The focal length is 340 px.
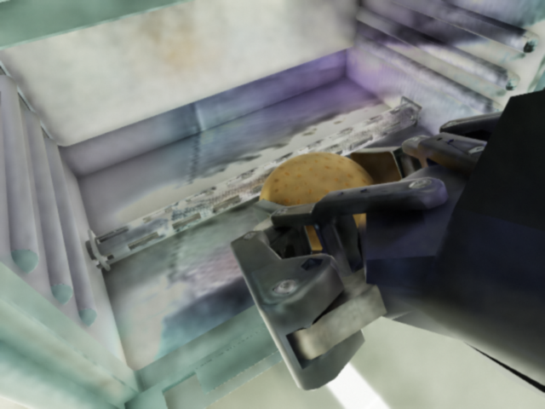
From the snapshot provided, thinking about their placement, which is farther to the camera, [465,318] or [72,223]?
[72,223]

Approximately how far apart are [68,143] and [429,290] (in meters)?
0.230

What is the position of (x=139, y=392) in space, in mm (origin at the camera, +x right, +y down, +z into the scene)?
(-57, 80, 148)

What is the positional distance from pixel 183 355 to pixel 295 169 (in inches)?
4.28

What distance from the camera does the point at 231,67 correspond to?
0.245 m

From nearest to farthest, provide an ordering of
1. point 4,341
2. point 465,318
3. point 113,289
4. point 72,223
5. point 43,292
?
point 465,318, point 4,341, point 43,292, point 72,223, point 113,289

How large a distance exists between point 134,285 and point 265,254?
0.369 ft

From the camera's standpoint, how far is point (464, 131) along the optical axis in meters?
0.154

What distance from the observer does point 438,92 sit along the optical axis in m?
0.236

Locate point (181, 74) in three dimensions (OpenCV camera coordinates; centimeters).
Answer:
(-6.1, -8.7, 23.0)

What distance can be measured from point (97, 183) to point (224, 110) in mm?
110

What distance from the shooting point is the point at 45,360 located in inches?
4.02

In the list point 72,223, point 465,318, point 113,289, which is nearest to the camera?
point 465,318

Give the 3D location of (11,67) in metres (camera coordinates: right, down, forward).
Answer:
(-0.138, -0.073, 0.183)

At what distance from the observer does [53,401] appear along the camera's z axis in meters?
0.105

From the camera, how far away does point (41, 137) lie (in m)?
0.183

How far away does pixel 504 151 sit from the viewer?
2.62 inches

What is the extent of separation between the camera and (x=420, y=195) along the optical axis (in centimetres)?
9.5

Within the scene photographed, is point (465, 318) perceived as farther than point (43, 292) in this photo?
No

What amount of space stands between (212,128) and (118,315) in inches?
6.31

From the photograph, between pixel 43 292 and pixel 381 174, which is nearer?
pixel 43 292

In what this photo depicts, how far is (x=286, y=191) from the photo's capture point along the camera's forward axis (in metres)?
0.182

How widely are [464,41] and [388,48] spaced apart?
6.1cm
